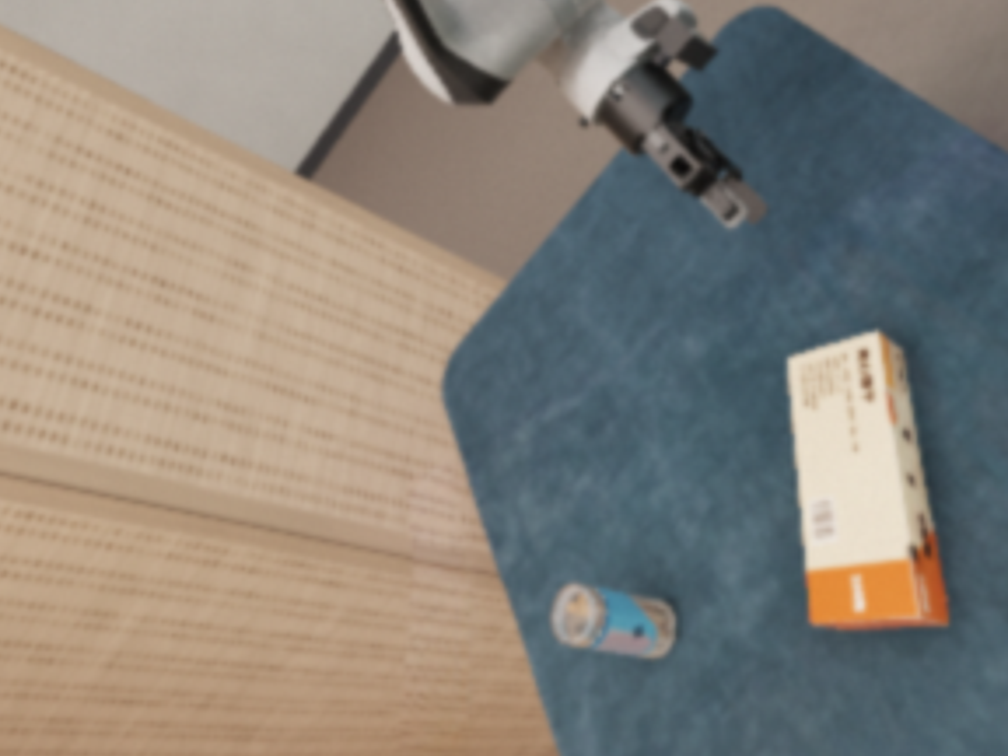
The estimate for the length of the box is 22.9cm.
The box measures 9.9cm across.
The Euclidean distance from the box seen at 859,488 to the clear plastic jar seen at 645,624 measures 24.1cm.
